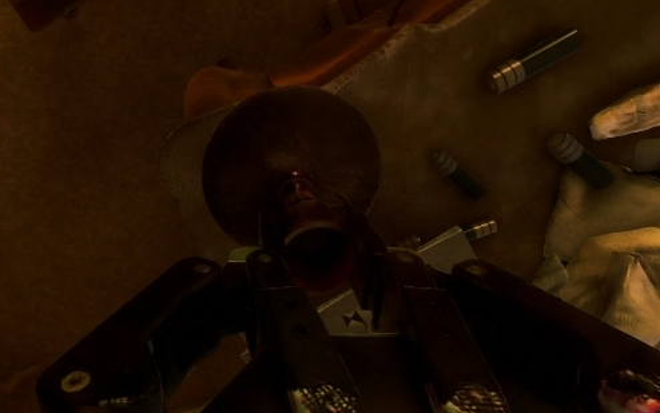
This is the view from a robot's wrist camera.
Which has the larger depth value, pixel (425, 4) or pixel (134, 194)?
Pixel (134, 194) sits farther back.
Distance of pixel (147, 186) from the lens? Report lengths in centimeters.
83.9 cm, roughly.
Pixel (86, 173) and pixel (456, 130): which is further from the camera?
pixel (86, 173)
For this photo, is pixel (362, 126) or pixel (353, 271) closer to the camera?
Pixel (353, 271) is nearer.
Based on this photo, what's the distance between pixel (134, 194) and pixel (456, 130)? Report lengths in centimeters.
That's roughly 71.4 cm.
